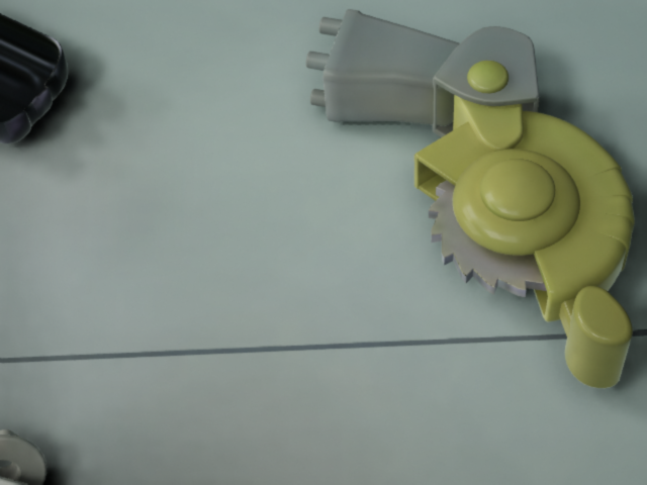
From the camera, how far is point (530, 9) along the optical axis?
0.588 metres

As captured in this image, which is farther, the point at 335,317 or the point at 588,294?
the point at 335,317

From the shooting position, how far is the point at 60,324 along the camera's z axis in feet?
1.703

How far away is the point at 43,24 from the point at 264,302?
18.4 cm

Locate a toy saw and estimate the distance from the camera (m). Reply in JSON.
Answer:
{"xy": [520, 234], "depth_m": 0.482}

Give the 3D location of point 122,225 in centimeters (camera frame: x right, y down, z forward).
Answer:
(-8.6, -0.7, 54.1)

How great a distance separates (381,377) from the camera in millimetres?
501

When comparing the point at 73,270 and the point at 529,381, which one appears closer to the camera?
the point at 529,381

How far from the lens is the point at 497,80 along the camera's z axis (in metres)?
0.517

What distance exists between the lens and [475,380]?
498mm

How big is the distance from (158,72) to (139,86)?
0.011 metres

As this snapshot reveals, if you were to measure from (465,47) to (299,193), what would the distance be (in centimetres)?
9.3

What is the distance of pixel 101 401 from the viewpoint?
1.645 feet

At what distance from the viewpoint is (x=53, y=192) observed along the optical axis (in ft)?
1.809

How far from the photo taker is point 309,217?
0.539m

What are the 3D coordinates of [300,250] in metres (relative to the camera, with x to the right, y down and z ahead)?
(-0.010, 0.003, 0.531)

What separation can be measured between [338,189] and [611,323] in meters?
0.142

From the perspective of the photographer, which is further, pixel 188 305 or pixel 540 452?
pixel 188 305
